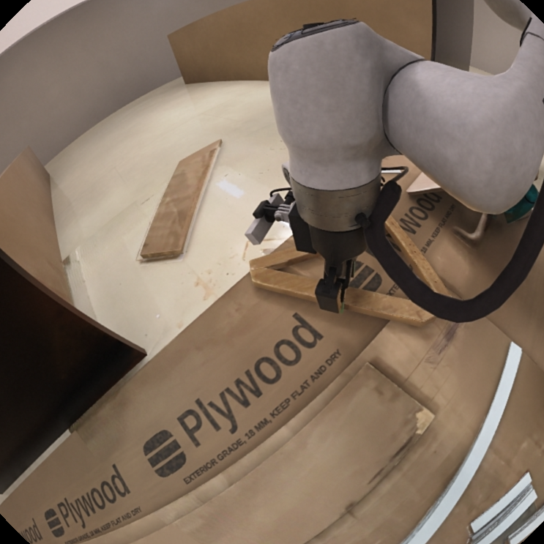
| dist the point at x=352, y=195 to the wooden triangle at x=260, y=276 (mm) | 285 |
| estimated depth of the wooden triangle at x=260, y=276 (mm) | 456 |
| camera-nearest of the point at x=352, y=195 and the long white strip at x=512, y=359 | point at x=352, y=195 |
